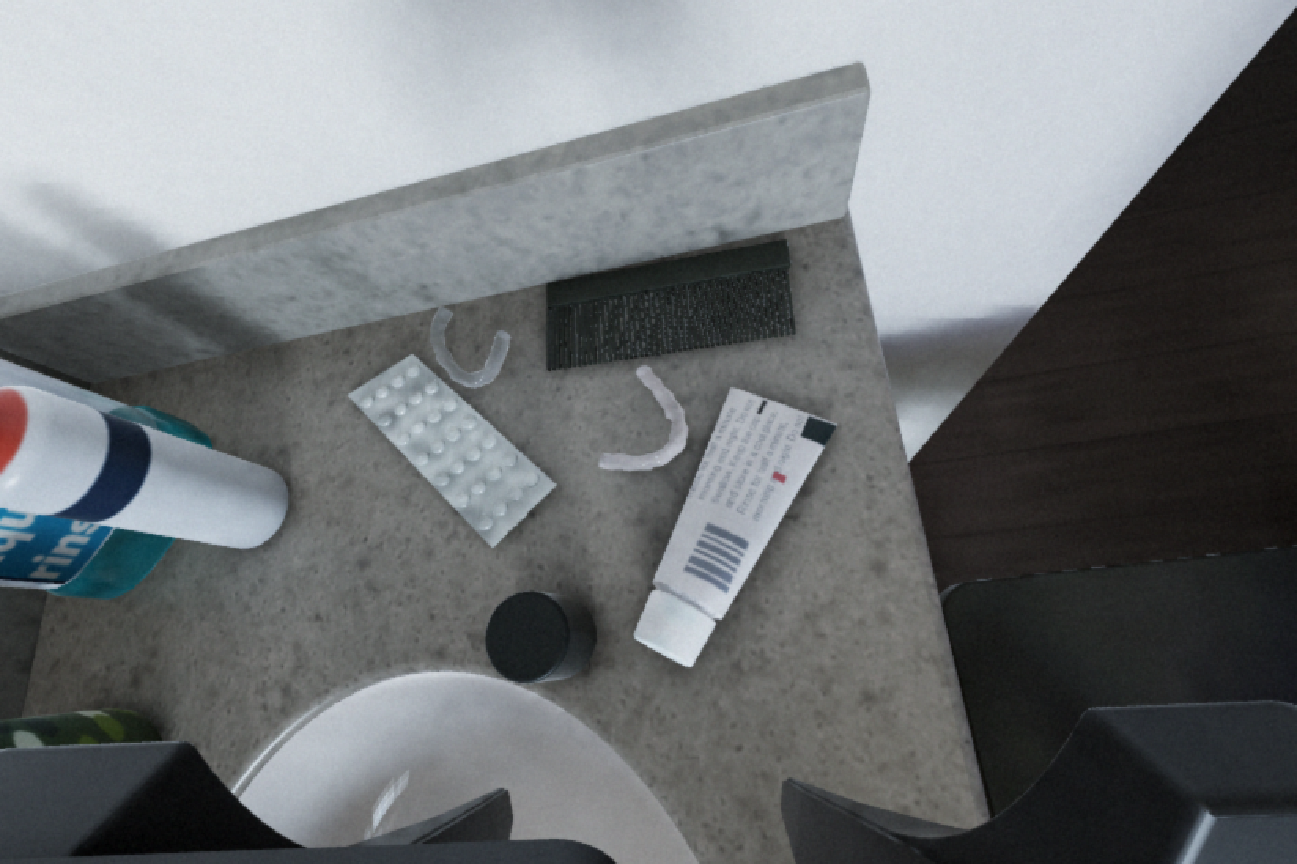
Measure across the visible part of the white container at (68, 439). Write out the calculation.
Physical span ≈ 5.3 cm
Edge pixels: (62, 517), (81, 404)
Span in pixels = √((81 - 62)² + (517 - 404)²) = 115 px
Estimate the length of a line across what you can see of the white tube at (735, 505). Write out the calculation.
Physical span ≈ 4.6 cm
Edge pixels: (691, 487), (778, 522)
Span in pixels = √((778 - 691)² + (522 - 487)²) = 94 px
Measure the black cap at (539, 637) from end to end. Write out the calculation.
Physical span ≈ 5.6 cm
Edge pixels: (484, 637), (596, 637)
Span in pixels = 596 - 484 = 112 px
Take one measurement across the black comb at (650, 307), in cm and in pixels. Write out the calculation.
Physical span ≈ 14.6 cm
Edge pixels: (546, 323), (790, 287)
Span in pixels = √((790 - 546)² + (323 - 287)²) = 247 px
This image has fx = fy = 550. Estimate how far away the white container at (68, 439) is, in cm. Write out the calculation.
Depth = focal length × physical span / span in pixels = 550 × 5.3 / 115 = 25.3 cm
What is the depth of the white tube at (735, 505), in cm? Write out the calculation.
Depth = focal length × physical span / span in pixels = 550 × 4.6 / 94 = 26.9 cm
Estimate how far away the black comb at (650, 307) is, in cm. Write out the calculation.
Depth = focal length × physical span / span in pixels = 550 × 14.6 / 247 = 32.5 cm
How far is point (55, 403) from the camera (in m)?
0.241
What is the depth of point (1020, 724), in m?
0.335
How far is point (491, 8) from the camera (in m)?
0.216
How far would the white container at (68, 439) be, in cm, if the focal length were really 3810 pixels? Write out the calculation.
Depth = focal length × physical span / span in pixels = 3810 × 5.3 / 115 = 175.6 cm
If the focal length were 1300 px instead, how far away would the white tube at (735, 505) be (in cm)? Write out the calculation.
Depth = focal length × physical span / span in pixels = 1300 × 4.6 / 94 = 63.6 cm
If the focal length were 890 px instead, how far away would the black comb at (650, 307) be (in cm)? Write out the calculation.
Depth = focal length × physical span / span in pixels = 890 × 14.6 / 247 = 52.6 cm
